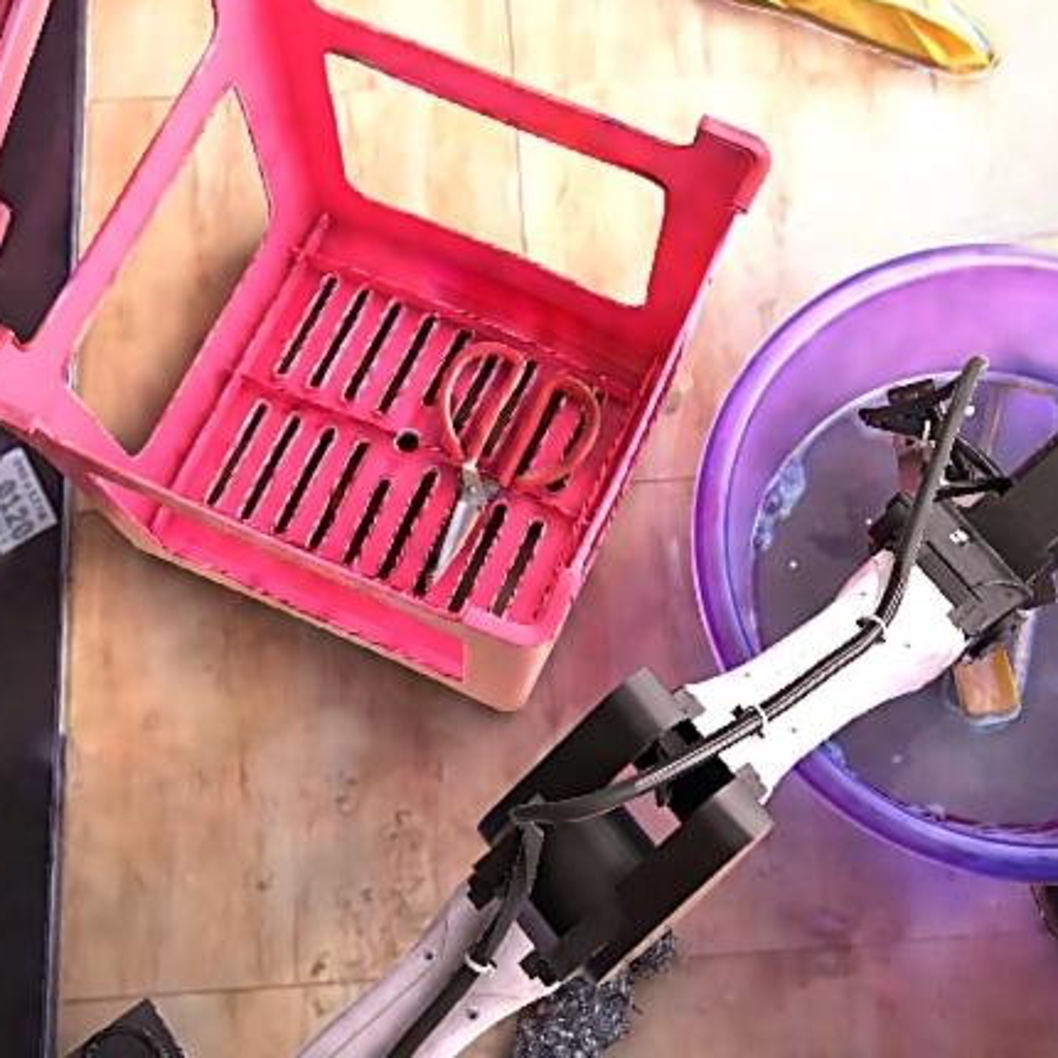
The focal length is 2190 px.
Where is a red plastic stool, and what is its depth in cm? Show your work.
Pixel: (291, 50)
Edges: (120, 194), (649, 432)
Size in the image = √((649 − 120)² + (432 − 194)²) = 580 px
Physical size ≈ 32.5 cm
Distance = focal length × physical size / size in the image = 2190 × 32.5 / 580 = 122.7 cm
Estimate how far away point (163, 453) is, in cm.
140.2
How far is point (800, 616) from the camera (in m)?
1.364
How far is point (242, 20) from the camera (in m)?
1.275
